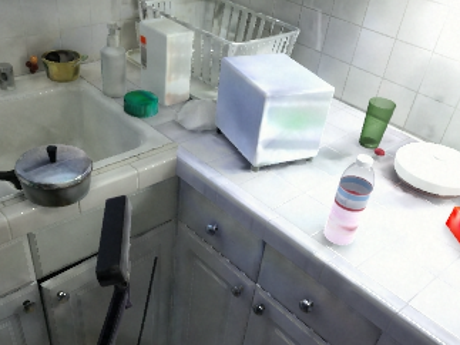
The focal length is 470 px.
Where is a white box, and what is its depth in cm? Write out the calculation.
Position in the image: (163, 79)
Endpoints: (166, 18), (166, 106)
Apparent span = 106 − 18 = 88 px
Physical span ≈ 24.0 cm
Distance from the camera = focal length × physical span ÷ apparent span = 470 × 24.0 ÷ 88 = 128.2 cm
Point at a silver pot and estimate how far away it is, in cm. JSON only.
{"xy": [49, 198], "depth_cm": 96.6}
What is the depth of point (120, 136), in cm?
134.4
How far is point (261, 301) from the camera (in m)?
1.164
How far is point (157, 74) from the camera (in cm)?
134.7
